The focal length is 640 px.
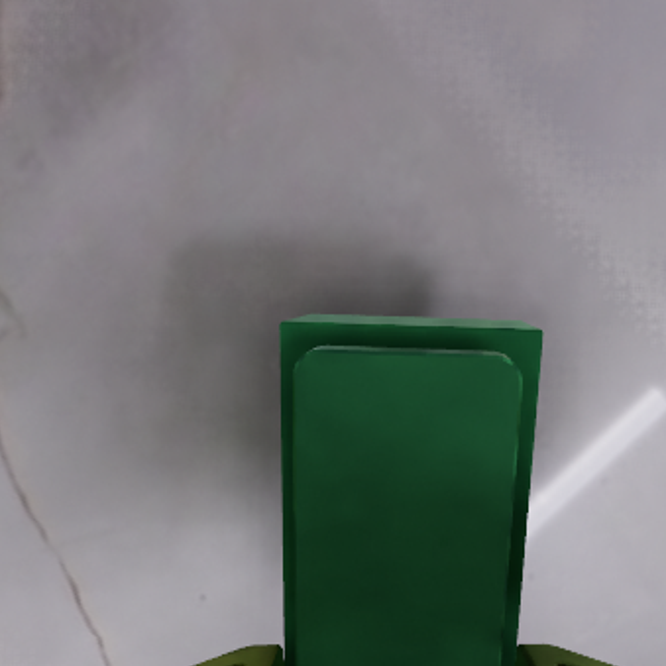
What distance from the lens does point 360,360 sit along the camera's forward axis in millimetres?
74

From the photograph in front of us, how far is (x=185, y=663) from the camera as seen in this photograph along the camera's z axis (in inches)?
4.86

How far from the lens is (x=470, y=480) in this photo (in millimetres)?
73

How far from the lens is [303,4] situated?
0.362ft

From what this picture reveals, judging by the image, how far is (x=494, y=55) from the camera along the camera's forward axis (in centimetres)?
11.1

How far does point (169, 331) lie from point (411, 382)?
5.7cm

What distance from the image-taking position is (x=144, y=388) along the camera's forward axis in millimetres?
117

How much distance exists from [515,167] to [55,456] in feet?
0.315

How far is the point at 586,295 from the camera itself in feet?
0.376

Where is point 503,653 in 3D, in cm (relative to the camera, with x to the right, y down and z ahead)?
(2.3, 4.3, 7.8)

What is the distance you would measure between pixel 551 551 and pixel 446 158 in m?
0.076

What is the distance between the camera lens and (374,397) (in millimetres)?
74

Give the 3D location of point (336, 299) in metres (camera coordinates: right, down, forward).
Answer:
(0.001, -0.005, 0.115)

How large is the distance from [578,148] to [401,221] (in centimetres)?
3.2

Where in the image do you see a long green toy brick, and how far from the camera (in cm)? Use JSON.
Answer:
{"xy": [427, 594], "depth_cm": 7.5}
